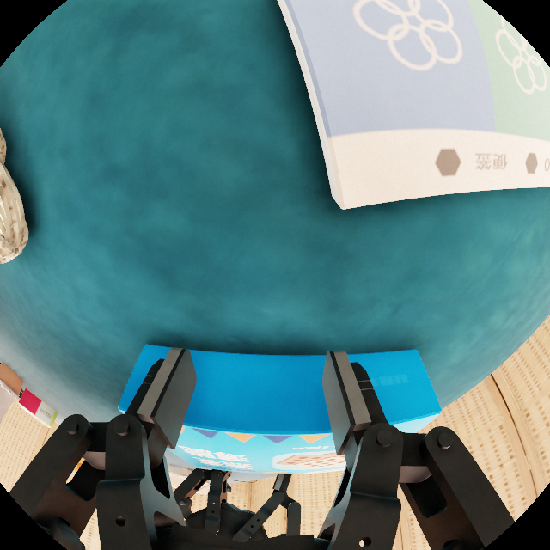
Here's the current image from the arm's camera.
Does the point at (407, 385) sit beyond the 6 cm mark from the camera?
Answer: yes
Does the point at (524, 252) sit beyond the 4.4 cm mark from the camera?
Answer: yes
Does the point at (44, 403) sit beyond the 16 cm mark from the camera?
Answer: yes
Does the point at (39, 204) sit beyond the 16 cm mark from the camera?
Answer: no
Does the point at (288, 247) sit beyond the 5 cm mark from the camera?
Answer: yes
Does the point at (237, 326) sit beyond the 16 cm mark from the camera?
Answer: no
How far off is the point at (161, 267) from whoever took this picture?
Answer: 9.4 cm
